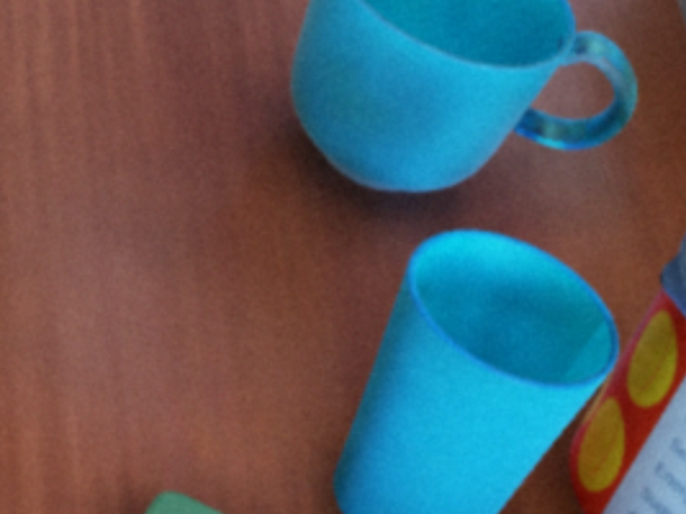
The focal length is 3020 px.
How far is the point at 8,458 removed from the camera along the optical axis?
1.777ft

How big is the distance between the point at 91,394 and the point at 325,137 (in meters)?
0.096

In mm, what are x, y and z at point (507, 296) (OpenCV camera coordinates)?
(31, 7, 562)

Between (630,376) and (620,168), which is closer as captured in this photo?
(630,376)

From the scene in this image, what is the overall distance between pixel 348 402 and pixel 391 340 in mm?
51

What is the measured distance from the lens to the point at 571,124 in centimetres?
64.5

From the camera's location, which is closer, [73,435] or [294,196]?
[73,435]

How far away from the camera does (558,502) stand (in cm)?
59.1

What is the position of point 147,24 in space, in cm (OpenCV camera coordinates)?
(-4.3, -5.1, 66.3)

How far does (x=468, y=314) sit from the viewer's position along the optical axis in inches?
22.22

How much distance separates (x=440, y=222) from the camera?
0.648 m

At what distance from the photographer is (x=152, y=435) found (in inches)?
22.08

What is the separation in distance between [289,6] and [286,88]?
3.3cm

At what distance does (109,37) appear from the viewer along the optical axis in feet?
2.145

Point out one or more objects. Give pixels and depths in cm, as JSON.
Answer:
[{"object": "turquoise mug", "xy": [435, 98], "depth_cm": 61.5}, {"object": "teal cup", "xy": [484, 394], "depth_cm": 52.8}]

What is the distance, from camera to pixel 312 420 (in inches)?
22.90

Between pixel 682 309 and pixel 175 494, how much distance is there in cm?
10.0

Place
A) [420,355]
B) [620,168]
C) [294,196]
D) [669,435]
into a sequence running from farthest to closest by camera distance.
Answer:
[620,168] → [294,196] → [669,435] → [420,355]
